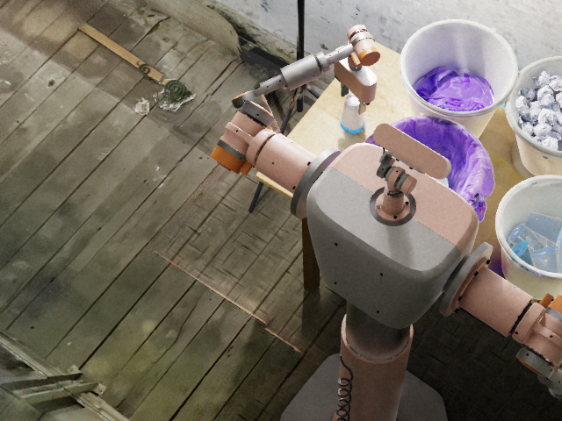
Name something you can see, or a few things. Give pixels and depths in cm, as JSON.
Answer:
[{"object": "white bucket", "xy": [435, 49], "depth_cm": 287.5}, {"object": "cup", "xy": [548, 224], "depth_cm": 263.8}, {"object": "tan strip", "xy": [90, 32], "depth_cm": 409.7}, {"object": "black stand", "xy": [299, 96], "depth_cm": 353.1}, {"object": "paper ball", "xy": [545, 96], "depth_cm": 270.6}, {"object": "large green mosquito coil", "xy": [176, 95], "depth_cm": 391.0}]

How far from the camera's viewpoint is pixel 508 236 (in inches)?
106.93

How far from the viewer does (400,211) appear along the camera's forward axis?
2.036m

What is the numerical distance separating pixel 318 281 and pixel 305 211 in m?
1.307

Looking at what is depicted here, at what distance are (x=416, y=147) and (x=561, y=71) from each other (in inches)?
40.18

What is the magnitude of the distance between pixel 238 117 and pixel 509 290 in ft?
2.211

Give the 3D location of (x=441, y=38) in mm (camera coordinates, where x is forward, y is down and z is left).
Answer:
(2848, -469, -436)

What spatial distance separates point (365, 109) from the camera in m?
2.862

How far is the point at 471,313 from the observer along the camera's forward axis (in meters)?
2.053

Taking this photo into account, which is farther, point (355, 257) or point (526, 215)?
point (526, 215)

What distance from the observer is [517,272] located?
2.572 meters

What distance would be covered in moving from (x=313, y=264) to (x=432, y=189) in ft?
4.258

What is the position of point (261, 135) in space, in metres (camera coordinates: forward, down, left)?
(2.208, -0.158, 0.042)

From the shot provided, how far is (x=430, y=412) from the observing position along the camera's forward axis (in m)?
3.295

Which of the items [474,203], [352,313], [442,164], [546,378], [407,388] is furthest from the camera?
[407,388]

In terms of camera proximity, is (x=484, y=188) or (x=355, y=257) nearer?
(x=355, y=257)

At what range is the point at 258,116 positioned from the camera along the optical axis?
87.43 inches

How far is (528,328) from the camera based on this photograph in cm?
198.5
